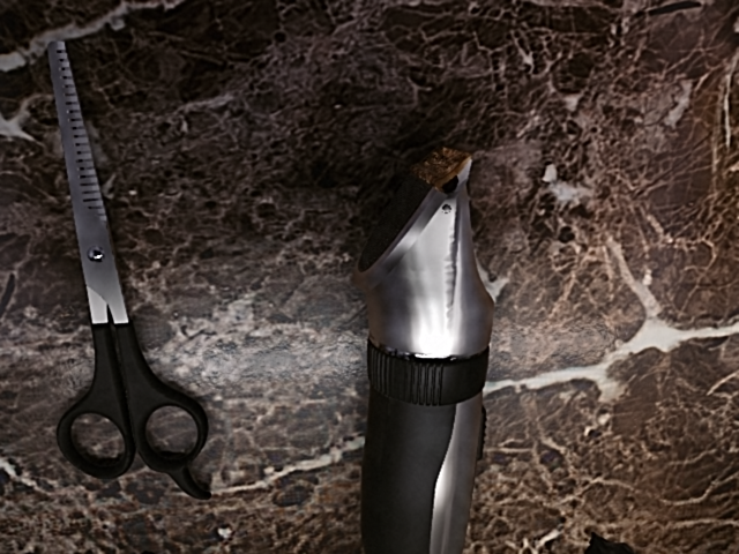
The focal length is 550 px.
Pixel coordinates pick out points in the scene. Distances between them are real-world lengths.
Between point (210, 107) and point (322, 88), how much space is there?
3.7 centimetres

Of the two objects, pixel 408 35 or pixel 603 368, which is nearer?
pixel 408 35

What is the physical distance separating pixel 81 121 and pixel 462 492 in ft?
0.56

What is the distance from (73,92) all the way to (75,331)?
0.08m

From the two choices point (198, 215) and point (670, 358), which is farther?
point (670, 358)

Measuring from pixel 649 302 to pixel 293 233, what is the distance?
5.30 inches

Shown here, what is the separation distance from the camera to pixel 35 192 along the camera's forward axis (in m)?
0.19

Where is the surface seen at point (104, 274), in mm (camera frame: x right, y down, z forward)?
(-90, -1, 189)

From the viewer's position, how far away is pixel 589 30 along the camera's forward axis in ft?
0.60

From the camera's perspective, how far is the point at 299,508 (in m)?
0.22

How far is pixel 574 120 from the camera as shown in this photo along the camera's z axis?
19.0 cm

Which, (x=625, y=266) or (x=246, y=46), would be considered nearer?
(x=246, y=46)

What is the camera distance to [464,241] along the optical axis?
0.506 ft

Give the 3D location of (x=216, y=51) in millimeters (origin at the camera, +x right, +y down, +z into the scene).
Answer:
(-49, -73, 178)

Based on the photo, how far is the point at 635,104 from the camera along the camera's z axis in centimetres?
19.0

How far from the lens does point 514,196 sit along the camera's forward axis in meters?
0.20

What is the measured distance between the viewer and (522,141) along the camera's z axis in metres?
0.19
